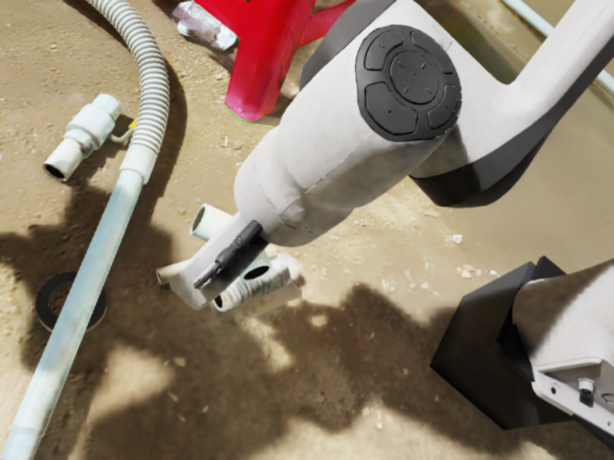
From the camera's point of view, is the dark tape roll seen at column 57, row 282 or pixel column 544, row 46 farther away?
the dark tape roll seen at column 57, row 282
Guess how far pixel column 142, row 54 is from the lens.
0.650 meters
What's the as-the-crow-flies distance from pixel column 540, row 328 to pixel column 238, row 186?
0.395 meters
